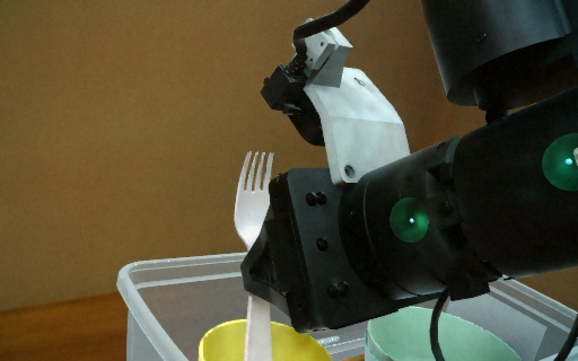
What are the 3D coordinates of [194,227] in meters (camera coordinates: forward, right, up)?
(0.568, -0.099, -0.049)

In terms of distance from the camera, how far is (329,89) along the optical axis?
0.253 m

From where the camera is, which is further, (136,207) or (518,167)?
(136,207)

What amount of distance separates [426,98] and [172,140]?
0.399 meters

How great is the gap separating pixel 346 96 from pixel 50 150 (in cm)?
29.5

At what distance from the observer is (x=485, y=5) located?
176 mm

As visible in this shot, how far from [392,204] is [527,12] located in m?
0.080

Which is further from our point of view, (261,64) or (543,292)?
(543,292)

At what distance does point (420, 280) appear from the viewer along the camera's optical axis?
20.9 centimetres

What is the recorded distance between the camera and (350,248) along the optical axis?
22.2cm

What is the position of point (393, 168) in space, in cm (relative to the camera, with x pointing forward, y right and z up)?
(21.7, 4.2, 0.5)

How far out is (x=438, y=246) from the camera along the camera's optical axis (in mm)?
194

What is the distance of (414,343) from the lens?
468mm

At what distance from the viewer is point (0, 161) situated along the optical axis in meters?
0.425

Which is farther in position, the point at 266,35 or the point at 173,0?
the point at 266,35

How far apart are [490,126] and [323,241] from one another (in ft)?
0.252

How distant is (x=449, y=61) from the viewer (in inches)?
7.47
